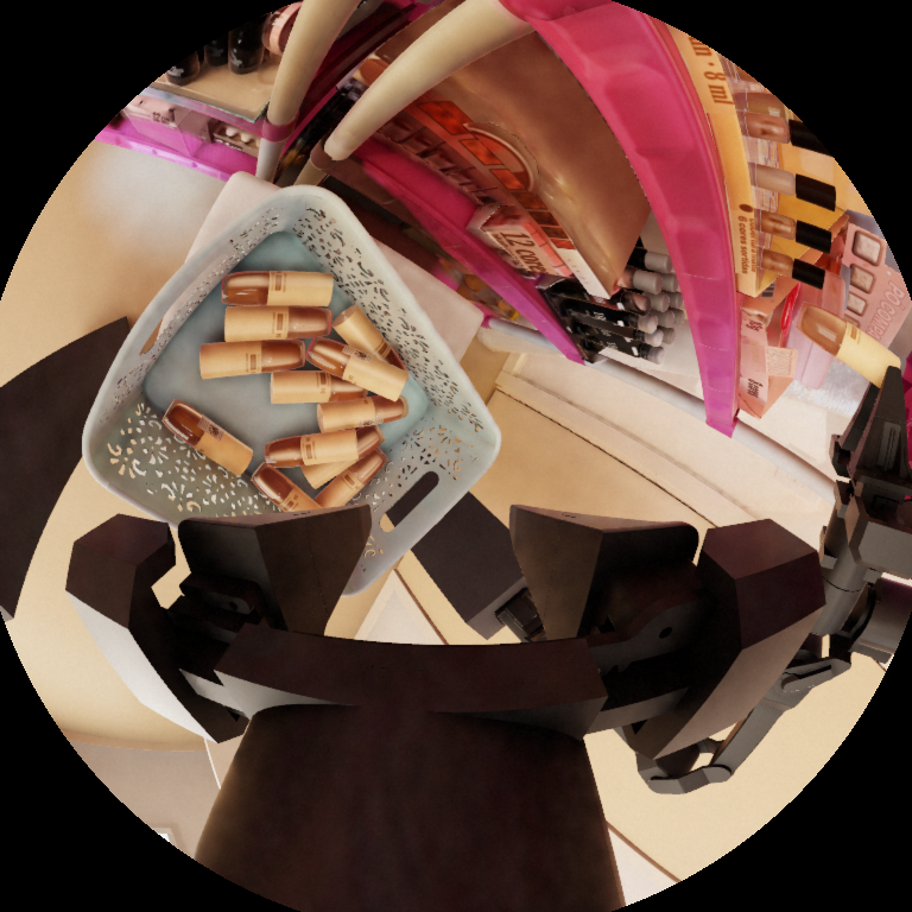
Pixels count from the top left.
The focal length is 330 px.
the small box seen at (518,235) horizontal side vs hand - Right.
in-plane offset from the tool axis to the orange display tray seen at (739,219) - 167 millimetres right / 161 millimetres up.
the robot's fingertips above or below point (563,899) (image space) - Above.
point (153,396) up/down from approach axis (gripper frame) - 55 millimetres up.
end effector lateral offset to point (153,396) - 243 millimetres left.
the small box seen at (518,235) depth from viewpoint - 311 millimetres.
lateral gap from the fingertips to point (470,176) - 22 millimetres right.
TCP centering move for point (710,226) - 147 millimetres right / 151 millimetres up.
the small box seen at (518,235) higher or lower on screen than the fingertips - Higher.
